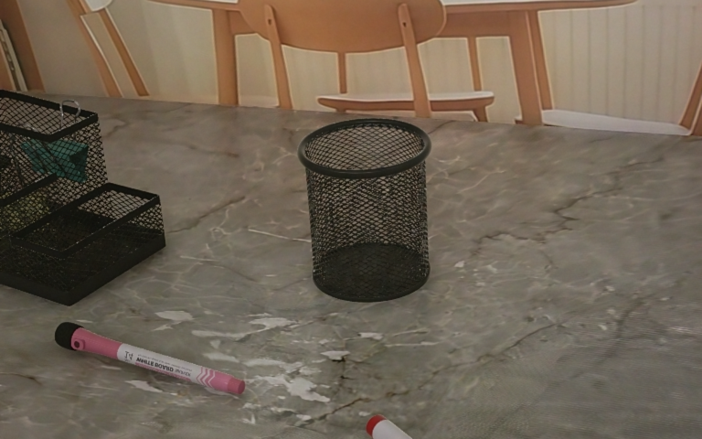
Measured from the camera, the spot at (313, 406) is 852 mm away.
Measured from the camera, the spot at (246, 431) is 833 mm away.
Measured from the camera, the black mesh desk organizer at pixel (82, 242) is 974 mm away.
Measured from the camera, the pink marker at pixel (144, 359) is 892 mm away.
